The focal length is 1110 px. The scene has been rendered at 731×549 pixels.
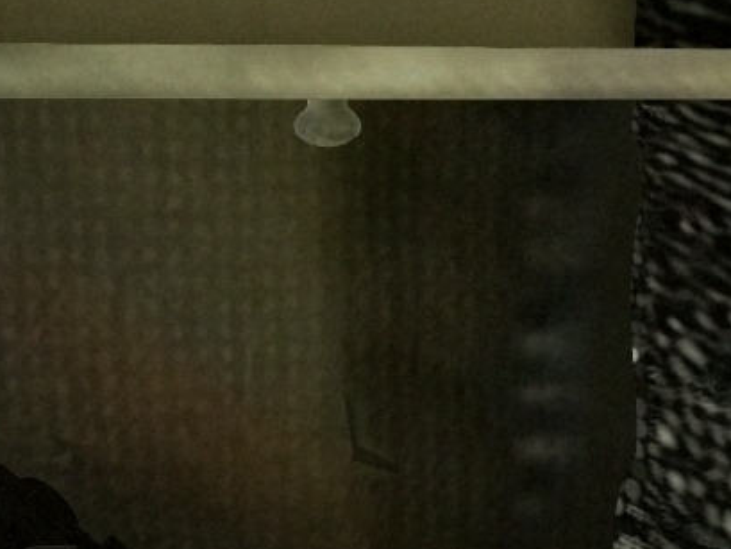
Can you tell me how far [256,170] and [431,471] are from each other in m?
0.304

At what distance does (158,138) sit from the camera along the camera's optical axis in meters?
0.902

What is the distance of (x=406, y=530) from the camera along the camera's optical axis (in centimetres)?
98.8

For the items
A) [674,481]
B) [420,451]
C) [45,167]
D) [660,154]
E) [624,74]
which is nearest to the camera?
[624,74]

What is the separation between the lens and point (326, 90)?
266 millimetres

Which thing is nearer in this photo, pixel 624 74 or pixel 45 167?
pixel 624 74

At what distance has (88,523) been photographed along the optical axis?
954mm

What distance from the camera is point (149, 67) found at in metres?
0.261

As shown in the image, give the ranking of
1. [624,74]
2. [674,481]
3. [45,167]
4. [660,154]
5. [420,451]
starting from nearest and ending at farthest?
[624,74], [660,154], [674,481], [45,167], [420,451]

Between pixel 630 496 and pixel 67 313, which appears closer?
pixel 630 496

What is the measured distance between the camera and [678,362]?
1.304ft

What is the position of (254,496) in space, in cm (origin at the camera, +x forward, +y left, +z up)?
(96.6, 9.5, -19.1)

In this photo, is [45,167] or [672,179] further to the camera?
[45,167]

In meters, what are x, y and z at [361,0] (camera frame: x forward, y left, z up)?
(0.333, 0.001, 0.082)

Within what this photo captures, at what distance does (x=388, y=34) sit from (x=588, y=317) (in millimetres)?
672

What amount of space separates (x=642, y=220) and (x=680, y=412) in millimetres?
72

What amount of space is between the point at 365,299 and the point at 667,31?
649 mm

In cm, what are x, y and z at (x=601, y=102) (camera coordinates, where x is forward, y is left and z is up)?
(93.6, -20.1, 14.7)

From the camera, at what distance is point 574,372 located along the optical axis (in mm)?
978

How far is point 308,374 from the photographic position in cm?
95.1

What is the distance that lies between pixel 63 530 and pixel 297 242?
0.287 meters

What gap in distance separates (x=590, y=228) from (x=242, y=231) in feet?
0.980

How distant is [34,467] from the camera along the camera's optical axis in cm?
94.0
